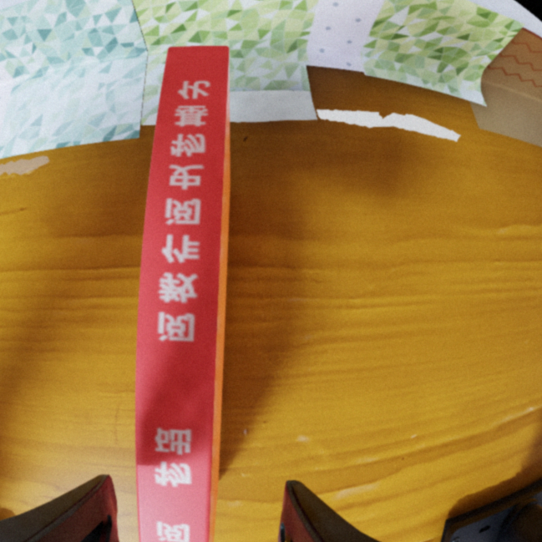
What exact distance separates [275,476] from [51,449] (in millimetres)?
191

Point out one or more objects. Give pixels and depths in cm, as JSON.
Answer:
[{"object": "book", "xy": [173, 477], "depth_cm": 9.2}]

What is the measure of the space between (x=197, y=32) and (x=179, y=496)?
348 mm

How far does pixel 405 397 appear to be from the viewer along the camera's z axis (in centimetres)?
26.5

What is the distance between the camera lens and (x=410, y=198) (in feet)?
0.951

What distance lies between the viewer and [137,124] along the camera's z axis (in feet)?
0.880

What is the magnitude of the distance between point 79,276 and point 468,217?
1.162ft

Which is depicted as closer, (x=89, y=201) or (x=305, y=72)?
(x=89, y=201)

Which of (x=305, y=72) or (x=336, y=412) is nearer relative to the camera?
(x=336, y=412)

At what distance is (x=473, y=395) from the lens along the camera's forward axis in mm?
273

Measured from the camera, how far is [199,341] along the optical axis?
0.326 ft

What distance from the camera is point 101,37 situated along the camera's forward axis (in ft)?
0.806

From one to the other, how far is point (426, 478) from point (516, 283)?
8.19 inches

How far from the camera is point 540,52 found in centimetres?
25.4

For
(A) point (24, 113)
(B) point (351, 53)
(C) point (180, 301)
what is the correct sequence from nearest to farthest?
(C) point (180, 301) < (A) point (24, 113) < (B) point (351, 53)

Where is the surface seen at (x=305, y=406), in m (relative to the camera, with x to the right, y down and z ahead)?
(0.029, 0.105, 0.254)

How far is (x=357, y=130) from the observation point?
294mm

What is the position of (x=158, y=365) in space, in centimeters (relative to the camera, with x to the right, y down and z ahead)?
(-3.3, 2.8, 9.7)
